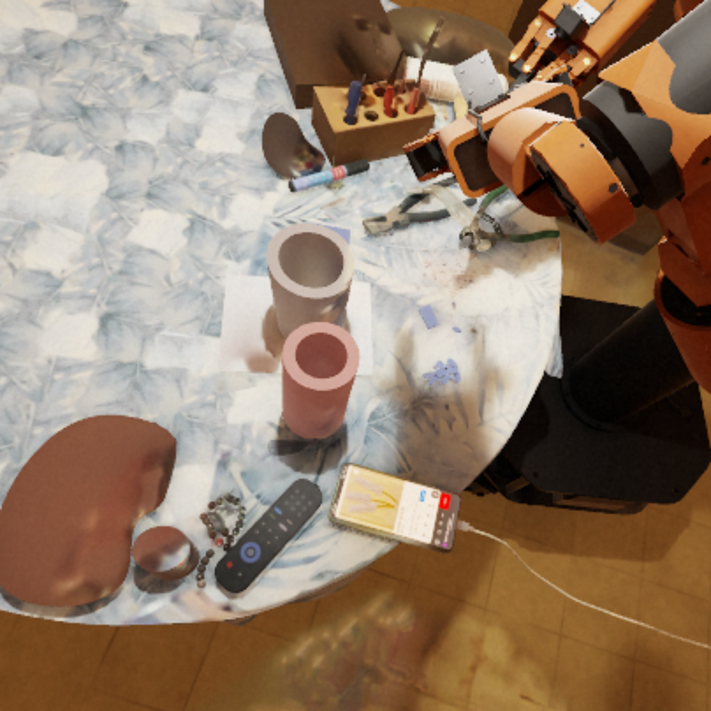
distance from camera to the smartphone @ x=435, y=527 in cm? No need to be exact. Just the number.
69
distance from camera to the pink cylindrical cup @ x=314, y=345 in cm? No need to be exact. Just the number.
63
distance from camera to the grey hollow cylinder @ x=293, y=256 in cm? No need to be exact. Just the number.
70
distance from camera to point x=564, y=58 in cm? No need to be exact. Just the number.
56
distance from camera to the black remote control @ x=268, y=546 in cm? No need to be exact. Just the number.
65
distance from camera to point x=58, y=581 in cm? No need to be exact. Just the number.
60
